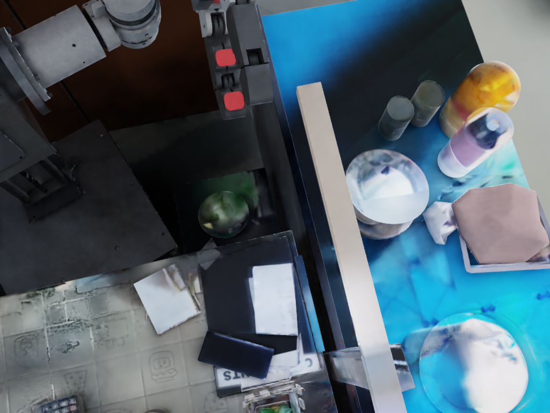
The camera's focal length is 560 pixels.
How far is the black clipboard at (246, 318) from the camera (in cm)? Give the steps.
Actual size ≈ 22.8 cm
Opposite edges: (207, 328), (303, 304)
Size in the image = √((303 − 207)² + (328 − 304)²) = 99 px
Depth = focal length × actual size / size in the image = 560 × 22.8 / 99 = 129.0 cm
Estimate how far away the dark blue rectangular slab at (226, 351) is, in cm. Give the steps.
Actual size ≈ 15.8 cm
Opposite edges: (202, 345), (270, 364)
Size in the image = √((270 − 202)² + (364 − 345)²) = 71 px
Depth = focal length × actual size / size in the image = 560 × 15.8 / 71 = 124.6 cm
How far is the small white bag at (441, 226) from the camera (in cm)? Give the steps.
Actual size ≈ 11.7 cm
Opposite edges: (435, 201), (445, 243)
Size in the image = √((445 − 435)² + (243 − 201)²) = 43 px
Depth = focal length × actual size / size in the image = 560 × 11.7 / 43 = 152.4 cm
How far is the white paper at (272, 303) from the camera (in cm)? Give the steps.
Actual size ≈ 16.1 cm
Opposite edges: (270, 264), (274, 334)
Size in the image = √((274 − 270)² + (334 − 264)²) = 70 px
Depth = focal length × actual size / size in the image = 560 × 16.1 / 70 = 128.8 cm
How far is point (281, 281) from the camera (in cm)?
130.1
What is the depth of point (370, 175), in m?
1.398
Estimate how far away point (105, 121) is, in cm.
214.4
